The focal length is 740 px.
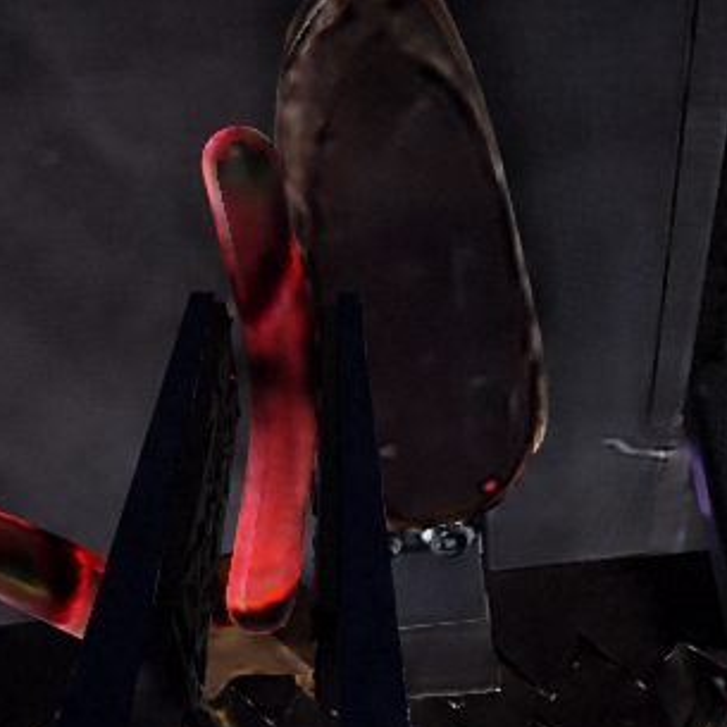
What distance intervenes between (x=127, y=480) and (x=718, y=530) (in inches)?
7.31

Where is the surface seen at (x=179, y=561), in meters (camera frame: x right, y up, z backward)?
(-0.020, -0.022, -0.085)

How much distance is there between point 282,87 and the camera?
13.4 centimetres

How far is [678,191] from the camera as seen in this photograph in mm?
180

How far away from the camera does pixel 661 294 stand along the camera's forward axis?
206 mm

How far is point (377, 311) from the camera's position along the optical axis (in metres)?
0.167

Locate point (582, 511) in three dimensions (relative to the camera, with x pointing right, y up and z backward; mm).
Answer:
(78, -51, -277)

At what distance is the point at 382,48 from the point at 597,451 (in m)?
0.168

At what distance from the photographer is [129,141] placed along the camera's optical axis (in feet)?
0.542

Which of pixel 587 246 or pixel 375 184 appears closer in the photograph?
pixel 375 184

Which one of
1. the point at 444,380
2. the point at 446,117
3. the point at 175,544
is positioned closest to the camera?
the point at 175,544

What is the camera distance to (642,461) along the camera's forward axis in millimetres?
258

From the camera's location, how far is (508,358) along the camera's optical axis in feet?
0.609

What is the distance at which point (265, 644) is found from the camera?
181mm

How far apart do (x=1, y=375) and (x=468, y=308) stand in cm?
13.9

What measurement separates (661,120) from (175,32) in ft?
0.367

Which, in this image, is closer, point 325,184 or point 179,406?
point 179,406

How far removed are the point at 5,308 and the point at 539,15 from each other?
155mm

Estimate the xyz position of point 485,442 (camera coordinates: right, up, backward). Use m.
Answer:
(0.031, -0.020, -0.198)

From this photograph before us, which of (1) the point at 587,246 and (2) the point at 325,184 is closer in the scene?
(2) the point at 325,184

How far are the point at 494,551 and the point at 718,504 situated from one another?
0.088 m

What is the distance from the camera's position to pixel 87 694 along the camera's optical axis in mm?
74

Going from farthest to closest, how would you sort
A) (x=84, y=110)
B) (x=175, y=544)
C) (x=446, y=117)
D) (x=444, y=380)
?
(x=444, y=380), (x=84, y=110), (x=446, y=117), (x=175, y=544)
